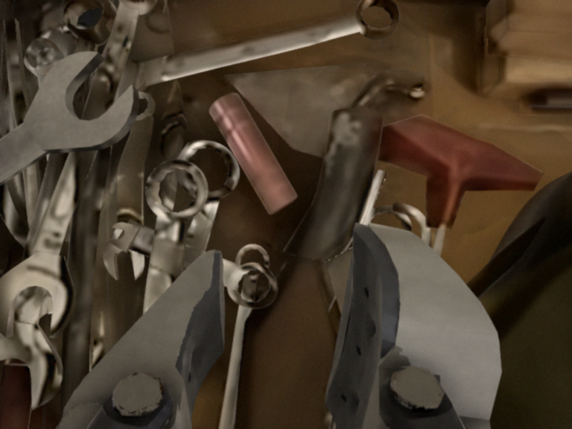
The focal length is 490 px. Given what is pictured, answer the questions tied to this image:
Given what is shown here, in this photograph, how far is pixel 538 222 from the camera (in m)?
0.23

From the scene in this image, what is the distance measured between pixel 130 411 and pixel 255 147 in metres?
0.19

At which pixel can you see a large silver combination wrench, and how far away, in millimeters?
(37,138), 237 millimeters

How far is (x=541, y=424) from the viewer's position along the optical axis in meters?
0.22

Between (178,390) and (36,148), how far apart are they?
0.631ft

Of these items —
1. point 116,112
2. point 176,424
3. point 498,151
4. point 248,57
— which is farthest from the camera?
point 248,57

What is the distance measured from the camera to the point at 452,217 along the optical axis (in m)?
0.25

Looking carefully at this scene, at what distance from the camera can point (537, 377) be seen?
0.21 m

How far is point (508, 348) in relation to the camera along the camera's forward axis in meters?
0.21

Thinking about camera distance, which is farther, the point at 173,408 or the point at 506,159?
the point at 506,159

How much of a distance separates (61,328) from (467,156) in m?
0.22

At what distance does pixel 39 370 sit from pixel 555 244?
240 millimetres

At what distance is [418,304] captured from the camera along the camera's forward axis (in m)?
0.08

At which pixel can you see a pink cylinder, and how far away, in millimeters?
[242, 132], 256 millimeters

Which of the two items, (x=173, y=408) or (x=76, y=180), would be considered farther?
(x=76, y=180)

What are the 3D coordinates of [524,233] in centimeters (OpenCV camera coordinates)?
(11.3, 0.9, 23.2)

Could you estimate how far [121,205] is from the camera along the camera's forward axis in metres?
0.26

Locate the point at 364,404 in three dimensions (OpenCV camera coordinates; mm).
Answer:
(16, 40, 103)

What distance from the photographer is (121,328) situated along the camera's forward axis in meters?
0.25
